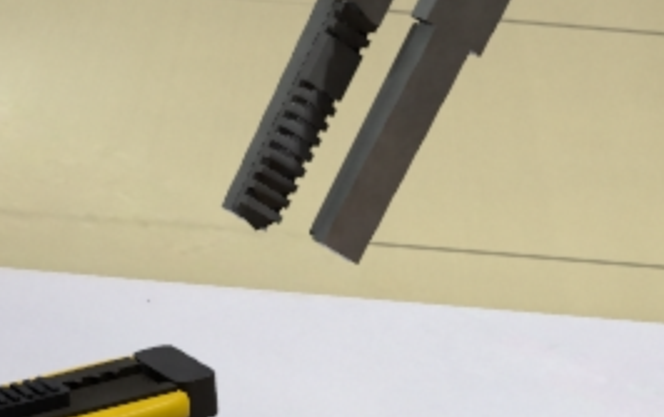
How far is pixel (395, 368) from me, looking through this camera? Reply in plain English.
1.61 meters, roughly.
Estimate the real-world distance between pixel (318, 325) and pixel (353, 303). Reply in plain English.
roughly 0.04 meters
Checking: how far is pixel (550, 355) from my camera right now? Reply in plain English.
Roughly 1.65 meters from the viewpoint.
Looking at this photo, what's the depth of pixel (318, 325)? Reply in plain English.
It's about 1.67 meters away.
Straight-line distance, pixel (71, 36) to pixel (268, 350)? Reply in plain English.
0.67 meters or so.
